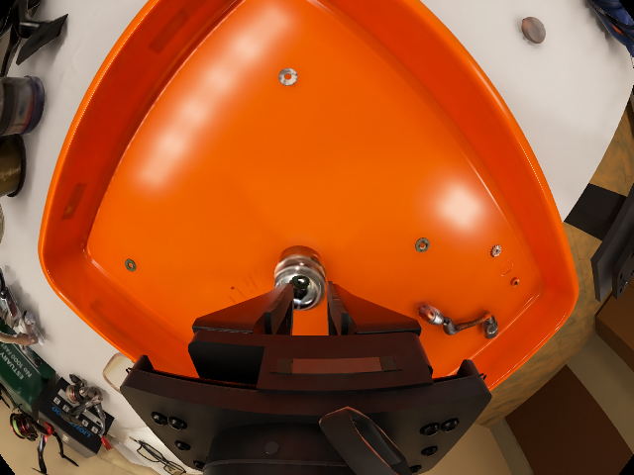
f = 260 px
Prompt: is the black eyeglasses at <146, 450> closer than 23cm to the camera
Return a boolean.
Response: False

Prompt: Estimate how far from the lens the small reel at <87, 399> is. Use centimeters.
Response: Roughly 22.9cm

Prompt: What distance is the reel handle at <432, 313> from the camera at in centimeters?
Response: Roughly 18.8cm

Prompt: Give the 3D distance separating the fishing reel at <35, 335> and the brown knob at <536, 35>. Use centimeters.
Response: Roughly 62.4cm

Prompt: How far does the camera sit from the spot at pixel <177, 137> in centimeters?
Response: Roughly 14.4cm

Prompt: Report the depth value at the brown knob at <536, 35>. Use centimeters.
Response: Roughly 11.0cm

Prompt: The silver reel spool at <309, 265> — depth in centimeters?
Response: Roughly 15.1cm

